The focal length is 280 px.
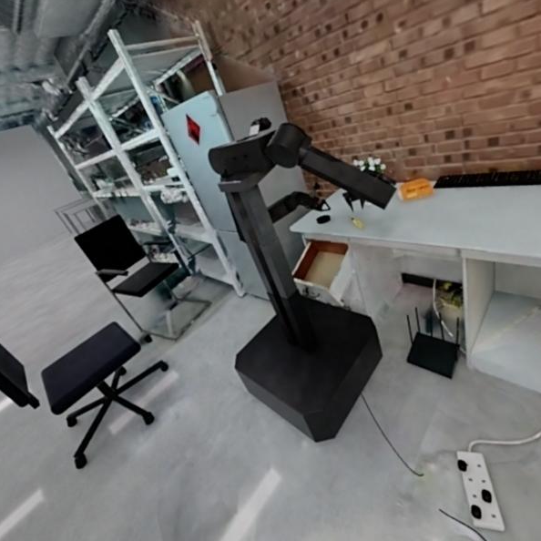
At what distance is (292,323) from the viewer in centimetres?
140.8

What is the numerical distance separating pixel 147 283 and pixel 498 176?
235.0 centimetres

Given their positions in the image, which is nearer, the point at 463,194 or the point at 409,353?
the point at 463,194

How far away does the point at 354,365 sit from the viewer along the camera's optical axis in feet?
4.41

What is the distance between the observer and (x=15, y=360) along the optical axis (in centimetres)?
166.9

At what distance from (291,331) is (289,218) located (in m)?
0.87

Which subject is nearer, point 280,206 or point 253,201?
point 253,201

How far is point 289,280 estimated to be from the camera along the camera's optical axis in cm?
129.0

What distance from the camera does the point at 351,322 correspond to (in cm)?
153.1

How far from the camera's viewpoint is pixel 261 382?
1.44m

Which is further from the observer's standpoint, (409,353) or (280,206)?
(409,353)

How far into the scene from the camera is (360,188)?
93.2 cm

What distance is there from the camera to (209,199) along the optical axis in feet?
6.69

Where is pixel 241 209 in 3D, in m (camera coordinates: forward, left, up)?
(1.166, 0.117, 0.253)

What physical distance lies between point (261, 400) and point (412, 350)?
83.1 cm

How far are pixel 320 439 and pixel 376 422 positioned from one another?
26.7cm

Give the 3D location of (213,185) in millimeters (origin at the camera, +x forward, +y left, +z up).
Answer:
(1895, 381, 578)
